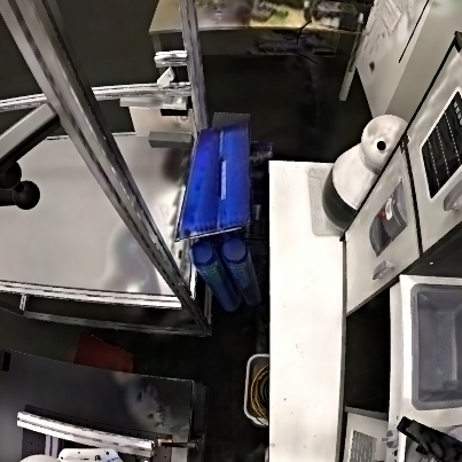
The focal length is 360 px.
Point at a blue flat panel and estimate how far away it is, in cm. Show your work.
Pixel: (210, 217)
Endpoints: (190, 181), (249, 181)
Size in pixels = 249 - 190 = 59 px
Real size ≈ 20.2 cm
Distance from the camera = focal length × real size / size in pixels = 360 × 20.2 / 59 = 123.3 cm
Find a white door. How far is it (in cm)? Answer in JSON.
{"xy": [460, 115], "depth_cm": 47.7}
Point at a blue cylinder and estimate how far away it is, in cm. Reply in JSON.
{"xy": [211, 267], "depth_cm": 119.0}
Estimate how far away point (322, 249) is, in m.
1.255
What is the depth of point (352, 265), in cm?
107.4
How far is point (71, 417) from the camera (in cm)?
80.3
